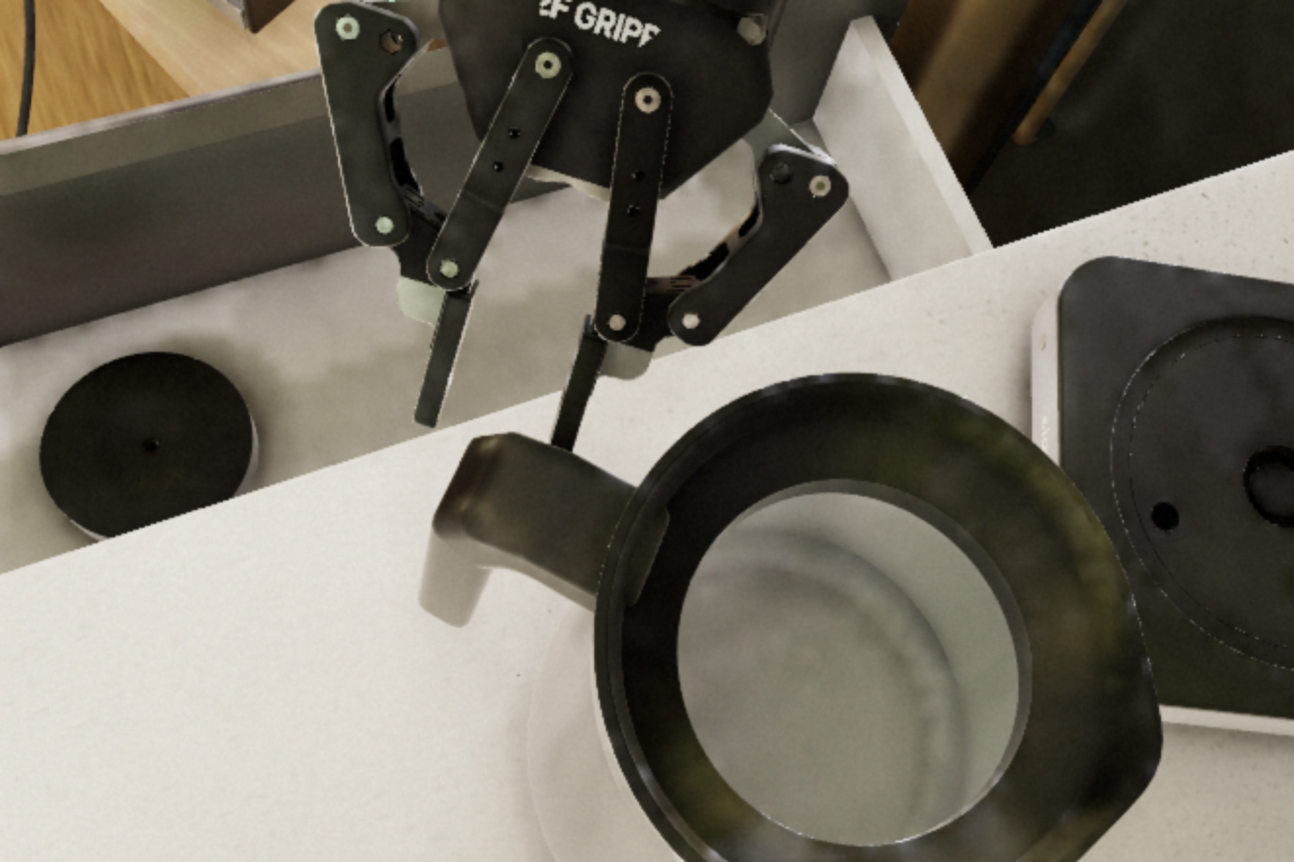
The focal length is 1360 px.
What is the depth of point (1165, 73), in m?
0.967
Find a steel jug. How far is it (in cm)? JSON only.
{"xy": [741, 632], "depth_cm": 48.0}
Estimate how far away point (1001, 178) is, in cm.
121.5
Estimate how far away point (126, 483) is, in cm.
60.9
